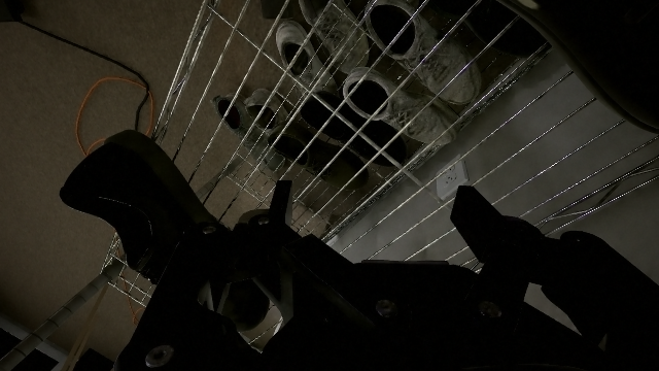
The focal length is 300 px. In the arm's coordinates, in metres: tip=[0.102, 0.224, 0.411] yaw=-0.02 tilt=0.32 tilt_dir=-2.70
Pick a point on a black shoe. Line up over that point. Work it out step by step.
Black shoe: pixel (115, 183)
Where the gripper would land: (407, 54)
Error right in the picture: about -0.278 m
Error up in the picture: about -0.098 m
Picture right, in the arm's axes = (cos(yaw), sin(yaw)) = (cos(-0.02), sin(-0.02)) = (1.000, -0.020)
Picture up, in the arm's axes = (-sin(yaw), cos(yaw)) = (0.020, 1.000)
Move = error right * picture right + error up * picture up = -0.278 * (1.000, -0.020) + (-0.098) * (0.020, 1.000) = (-0.280, -0.092) m
Goal = tip + move = (0.102, 0.224) + (-0.280, -0.092) = (-0.178, 0.132) m
Distance to move = sqrt((-0.280)^2 + (-0.092)^2) = 0.295 m
Lined up already (within 0.02 m)? 0.295 >= 0.02, so no
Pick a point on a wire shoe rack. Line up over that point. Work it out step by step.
Wire shoe rack: pixel (185, 56)
Where the gripper would land: (407, 54)
Error right in the picture: about -0.213 m
Error up in the picture: about 0.029 m
Picture right, in the arm's axes = (cos(yaw), sin(yaw)) = (cos(-0.02), sin(-0.02)) = (1.000, -0.020)
Picture up, in the arm's axes = (-sin(yaw), cos(yaw)) = (0.020, 1.000)
Move = error right * picture right + error up * picture up = -0.213 * (1.000, -0.020) + 0.029 * (0.020, 1.000) = (-0.212, 0.033) m
Goal = tip + move = (0.102, 0.224) + (-0.212, 0.033) = (-0.110, 0.257) m
Distance to move = sqrt((-0.212)^2 + 0.033^2) = 0.215 m
Lined up already (within 0.02 m)? 0.215 >= 0.02, so no
